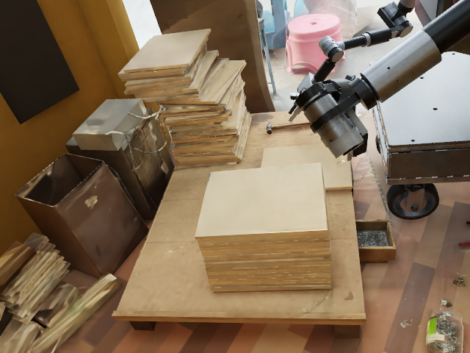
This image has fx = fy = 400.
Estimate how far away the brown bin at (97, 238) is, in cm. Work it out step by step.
True size ≈ 41.7 cm
Opposite edges: (49, 165), (122, 263)
Size in pixels = √((122 - 49)² + (263 - 165)²) = 122 px
Depth = focal length × true size / size in pixels = 400 × 41.7 / 122 = 136.7 cm
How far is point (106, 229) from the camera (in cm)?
133.5
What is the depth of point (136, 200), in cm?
149.7
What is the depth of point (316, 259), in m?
0.973
